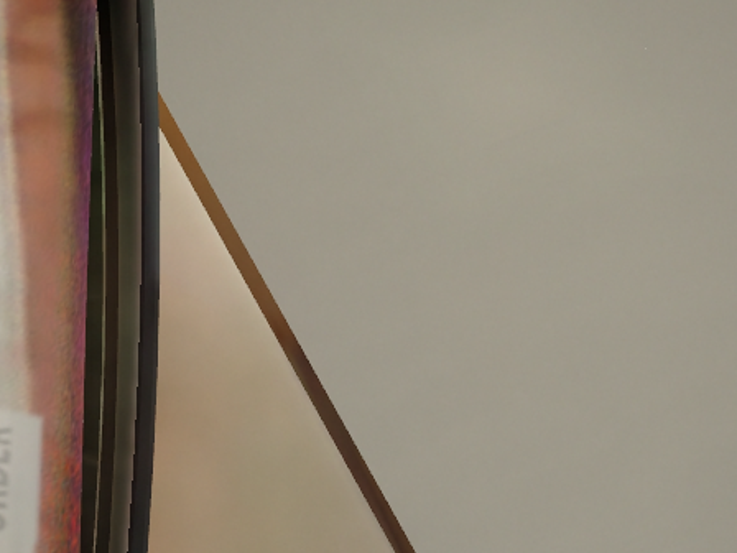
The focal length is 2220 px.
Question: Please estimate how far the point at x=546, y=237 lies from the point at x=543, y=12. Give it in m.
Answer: 0.19

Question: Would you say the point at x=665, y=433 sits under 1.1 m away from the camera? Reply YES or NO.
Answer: NO

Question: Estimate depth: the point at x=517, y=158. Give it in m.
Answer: 1.61

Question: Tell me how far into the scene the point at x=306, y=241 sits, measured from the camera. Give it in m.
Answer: 1.56

